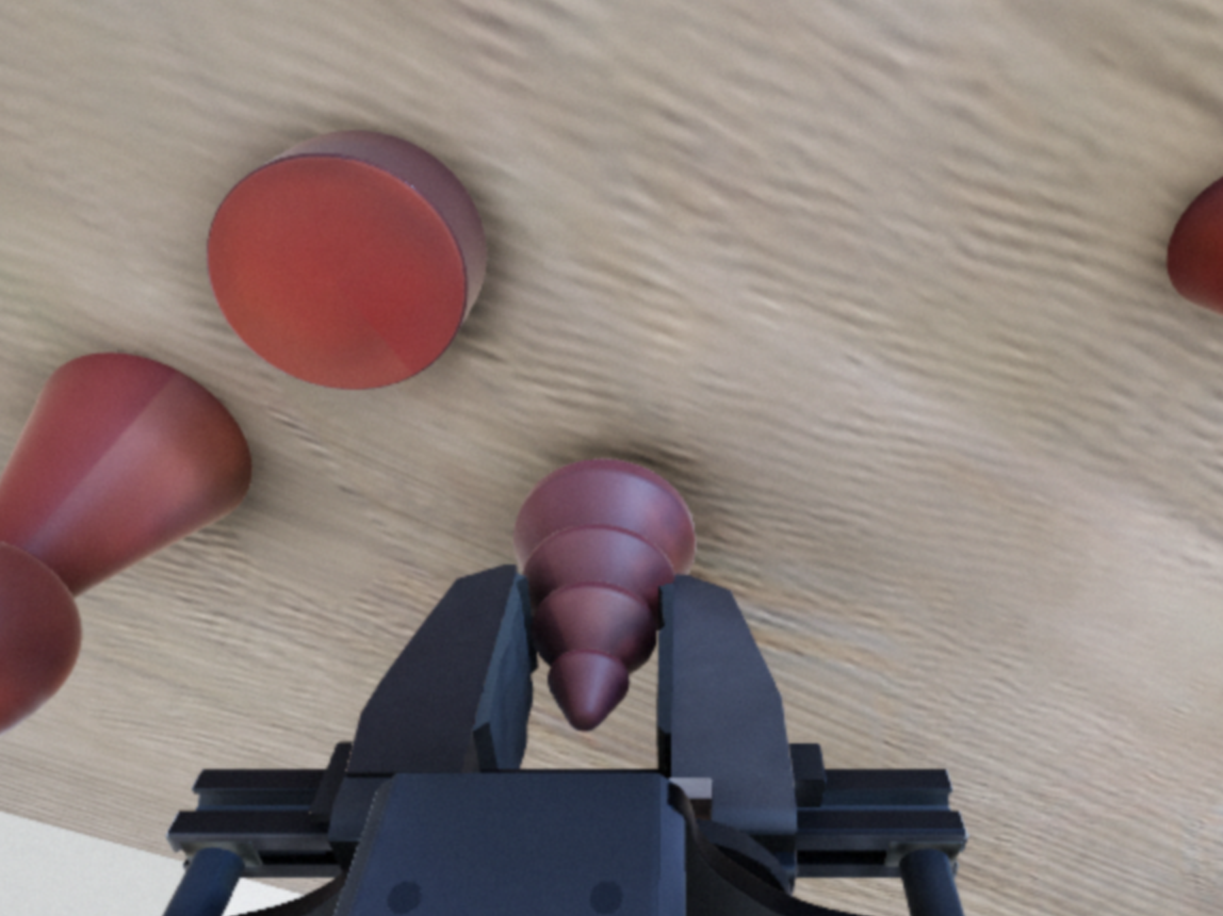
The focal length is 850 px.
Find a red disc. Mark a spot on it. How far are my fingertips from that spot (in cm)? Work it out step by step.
Where the fingertips would meet: pixel (598, 614), depth ≈ 14.9 cm
Red disc: pixel (320, 265), depth ≈ 13.1 cm
Forward = object depth - fingertip depth = 13.1 - 14.9 = -1.8 cm
Right of the fingertips ≈ -4.1 cm
Down from the fingertips ≈ -5.6 cm
Total distance = √(forward² + right² + down²) = √((-1.8)² + (-4.1)² + (-5.6)²) = 7.2 cm
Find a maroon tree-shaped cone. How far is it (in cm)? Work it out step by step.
Pixel: (601, 574)
Opposite edges: (548, 664), (639, 465)
Span in pixels = √((639 - 548)² + (664 - 465)²) = 219 px
Physical span ≈ 3.9 cm
Distance = focal length × physical span / span in pixels = 850 × 3.9 / 219 = 15.1 cm
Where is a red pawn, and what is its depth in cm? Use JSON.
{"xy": [158, 437], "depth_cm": 15.2}
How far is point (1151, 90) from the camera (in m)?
0.130
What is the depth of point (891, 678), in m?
0.204
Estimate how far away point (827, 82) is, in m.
0.130
